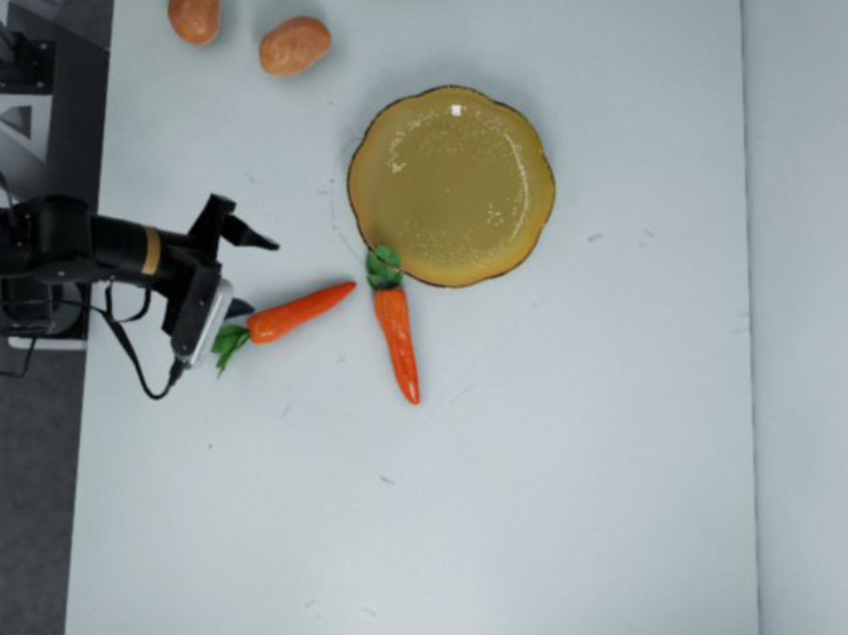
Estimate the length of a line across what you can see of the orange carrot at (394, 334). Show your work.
Real span ≈ 16.5 cm
Edges: (381, 262), (406, 399)
Span in pixels = √((406 - 381)² + (399 - 262)²) = 139 px
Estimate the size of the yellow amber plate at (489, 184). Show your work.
Real span ≈ 24.3 cm
Edges: (359, 144), (541, 230)
Span in pixels = √((541 - 359)² + (230 - 144)²) = 201 px
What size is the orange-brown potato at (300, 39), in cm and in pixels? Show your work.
Real span ≈ 9.4 cm
Edges: (262, 68), (323, 22)
Span in pixels = √((323 - 262)² + (68 - 22)²) = 76 px
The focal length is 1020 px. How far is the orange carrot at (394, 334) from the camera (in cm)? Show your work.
Distance from the camera = focal length · real span / span in pixels = 1020 · 16.5 / 139 = 121.1 cm
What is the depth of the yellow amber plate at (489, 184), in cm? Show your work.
Distance from the camera = focal length · real span / span in pixels = 1020 · 24.3 / 201 = 123.3 cm
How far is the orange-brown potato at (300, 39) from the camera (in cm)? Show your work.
Distance from the camera = focal length · real span / span in pixels = 1020 · 9.4 / 76 = 126.2 cm
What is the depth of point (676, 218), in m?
1.27
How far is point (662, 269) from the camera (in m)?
1.26
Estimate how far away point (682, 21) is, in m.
1.31
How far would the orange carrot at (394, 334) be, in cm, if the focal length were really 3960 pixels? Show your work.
Distance from the camera = focal length · real span / span in pixels = 3960 · 16.5 / 139 = 470.1 cm
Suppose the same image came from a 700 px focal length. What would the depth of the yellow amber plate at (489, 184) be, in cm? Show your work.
Distance from the camera = focal length · real span / span in pixels = 700 · 24.3 / 201 = 84.6 cm
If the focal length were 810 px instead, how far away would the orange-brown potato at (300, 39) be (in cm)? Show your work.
Distance from the camera = focal length · real span / span in pixels = 810 · 9.4 / 76 = 100.2 cm
